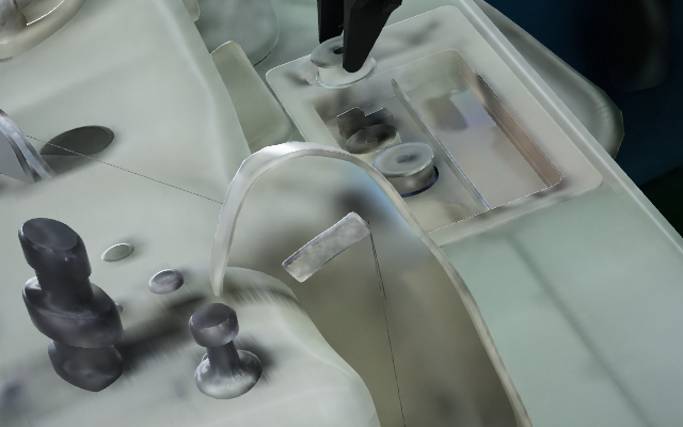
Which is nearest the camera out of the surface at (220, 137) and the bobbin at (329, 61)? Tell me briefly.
I'd say the surface at (220, 137).

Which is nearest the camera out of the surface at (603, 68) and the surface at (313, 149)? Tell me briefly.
I'd say the surface at (313, 149).

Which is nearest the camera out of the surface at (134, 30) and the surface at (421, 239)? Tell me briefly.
I'd say the surface at (421, 239).

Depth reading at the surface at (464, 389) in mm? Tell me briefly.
Roughly 576 mm from the viewpoint.

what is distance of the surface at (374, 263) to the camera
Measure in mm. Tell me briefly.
That's 558 mm.

